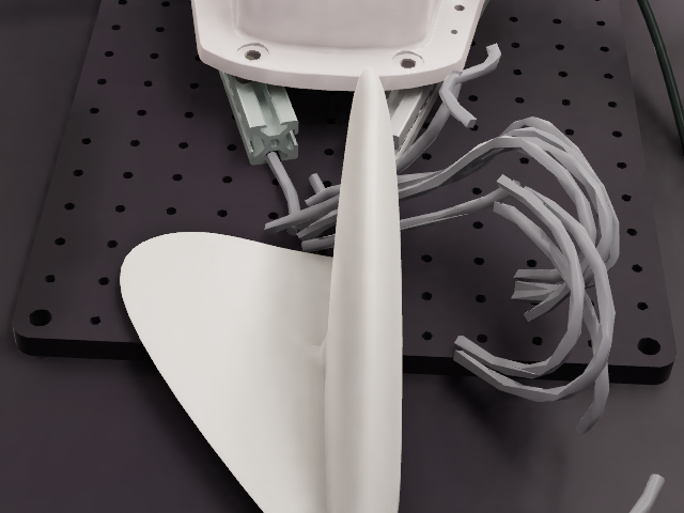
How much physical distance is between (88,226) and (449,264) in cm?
17.8

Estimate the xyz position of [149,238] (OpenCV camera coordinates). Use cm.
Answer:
(-9.4, -0.9, 70.6)

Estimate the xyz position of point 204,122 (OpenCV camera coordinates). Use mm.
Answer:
(-73, -71, 771)

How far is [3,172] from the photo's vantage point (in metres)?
0.758

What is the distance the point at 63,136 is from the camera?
2.559ft

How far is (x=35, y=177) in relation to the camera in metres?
0.755

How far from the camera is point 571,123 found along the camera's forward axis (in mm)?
778

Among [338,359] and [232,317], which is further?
[232,317]

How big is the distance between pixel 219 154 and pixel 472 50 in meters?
0.167

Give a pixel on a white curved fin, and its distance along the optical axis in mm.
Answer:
(296, 401), 625 mm

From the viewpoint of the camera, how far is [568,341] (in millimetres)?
600

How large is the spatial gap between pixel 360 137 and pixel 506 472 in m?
0.157

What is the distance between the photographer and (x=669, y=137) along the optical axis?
792 millimetres

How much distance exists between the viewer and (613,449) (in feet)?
2.087

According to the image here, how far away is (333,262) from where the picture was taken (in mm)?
627

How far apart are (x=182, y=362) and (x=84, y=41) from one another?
0.907 feet

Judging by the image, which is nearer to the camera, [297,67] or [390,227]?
[390,227]

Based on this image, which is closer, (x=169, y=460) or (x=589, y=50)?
(x=169, y=460)
